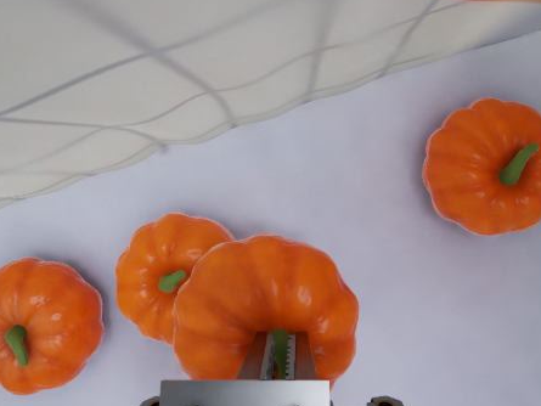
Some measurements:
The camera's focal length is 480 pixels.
The photo places the spot at pixel x=184, y=190 at a depth of 34.0 centimeters.
The actual distance between the orange pumpkin at x=23, y=348 and the spot at pixel x=499, y=264 is close to 30.7 centimeters.
Ranking the orange pumpkin at x=23, y=348 and the spot at pixel x=219, y=345 by depth, the farther comes out as the orange pumpkin at x=23, y=348.
From the camera's viewpoint, the farther of the spot at pixel x=456, y=118 and the spot at pixel x=438, y=309 is the spot at pixel x=438, y=309.
Relative to the camera, the spot at pixel x=321, y=208 sits at a depth of 33.2 centimeters.
Judging by eye, the spot at pixel x=416, y=277 is 32.9 centimeters from the camera.
